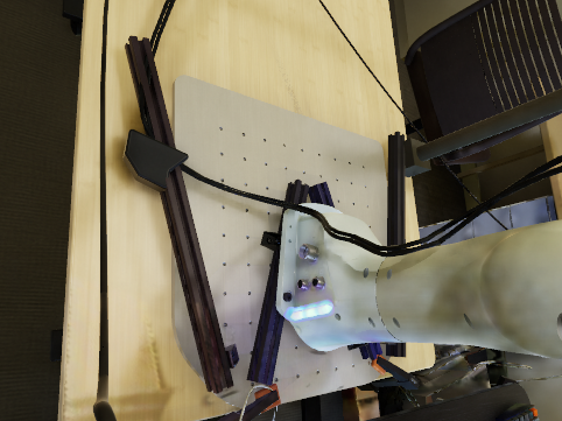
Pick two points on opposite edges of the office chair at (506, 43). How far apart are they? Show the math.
Actual size ≈ 54.8 cm
Edges: (410, 83), (561, 21)
Size in pixels = √((561 - 410)² + (83 - 21)²) = 163 px
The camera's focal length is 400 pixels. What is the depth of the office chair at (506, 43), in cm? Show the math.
Distance = focal length · actual size / size in pixels = 400 · 54.8 / 163 = 134.5 cm
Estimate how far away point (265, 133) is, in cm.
63.9
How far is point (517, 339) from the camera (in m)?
0.293
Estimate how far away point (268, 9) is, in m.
0.717
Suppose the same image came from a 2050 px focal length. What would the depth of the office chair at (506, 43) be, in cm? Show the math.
Distance = focal length · actual size / size in pixels = 2050 · 54.8 / 163 = 689.2 cm
